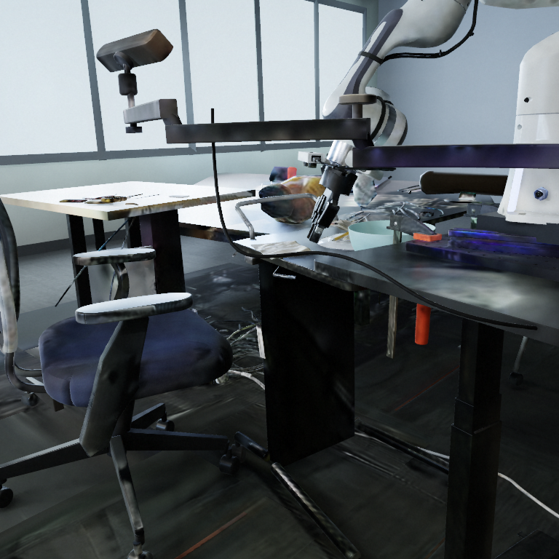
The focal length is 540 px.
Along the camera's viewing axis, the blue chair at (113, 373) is 3.8 feet out.
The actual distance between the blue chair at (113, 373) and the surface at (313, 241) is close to 1.7 feet.
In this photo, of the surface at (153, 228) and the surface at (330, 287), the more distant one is the surface at (153, 228).
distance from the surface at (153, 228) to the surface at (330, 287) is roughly 3.3 feet
